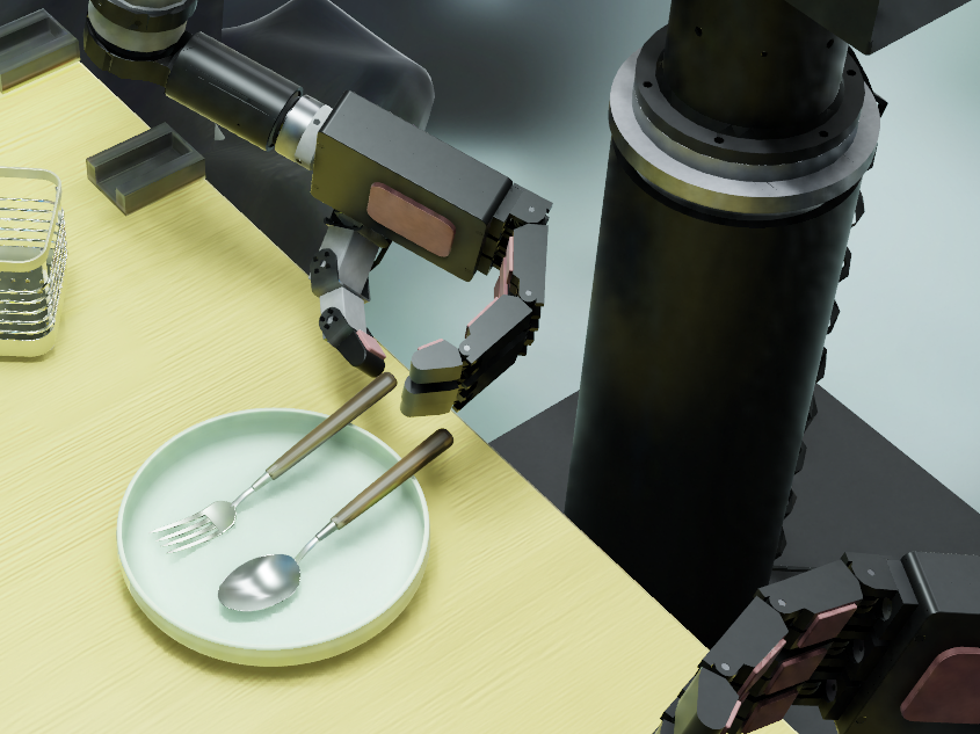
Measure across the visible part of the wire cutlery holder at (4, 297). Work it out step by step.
Physical size ~ 13.9 cm
Opposite edges: (4, 165), (4, 355)
Size in pixels = 355 - 165 = 190 px
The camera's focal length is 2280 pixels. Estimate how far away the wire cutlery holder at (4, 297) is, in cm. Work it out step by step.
Depth = focal length * physical size / size in pixels = 2280 * 13.9 / 190 = 166.8 cm
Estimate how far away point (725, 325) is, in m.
1.521
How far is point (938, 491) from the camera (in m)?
2.057
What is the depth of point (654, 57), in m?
1.493
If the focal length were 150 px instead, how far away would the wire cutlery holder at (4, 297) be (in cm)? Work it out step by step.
Depth = focal length * physical size / size in pixels = 150 * 13.9 / 190 = 11.0 cm
